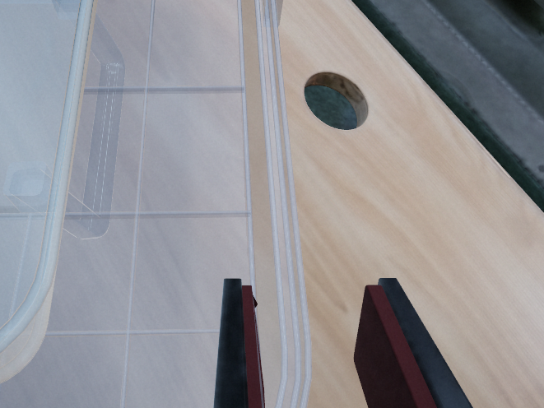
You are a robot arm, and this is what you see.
If I drew a straight line from the point at <254, 332> to the point at <360, 244>, how long would it be? [inches] A rough figure will do. Tell me briefly. The real-world distance between the point at <254, 332> and the point at <360, 244> is approximately 9in.
What's the depth of the point at <399, 35> in this frame? [inches] A rough figure will do. Tell me briefly. From the lens, the point at <399, 35> is about 54in away.
Let me know the depth of the point at <360, 50>. [inches] A rough figure will do. Tell me briefly. Measured from the camera, the point at <360, 50> is 15in away.
Find the difference in distance from the camera, the point at <513, 103> versus the point at <254, 332>. [inches] A rough figure will do. Tell me briefly. From the camera, the point at <513, 103> is more distant than the point at <254, 332> by 52in.
the depth at the point at <360, 244>? [inches] A rough figure will do. Tell me briefly. The depth of the point at <360, 244> is 12in.
Any idea how far the point at <502, 193> is from the point at <399, 35>? [inches] A rough figure will do. Tell me briefly. The point at <502, 193> and the point at <399, 35> sit about 45in from each other.
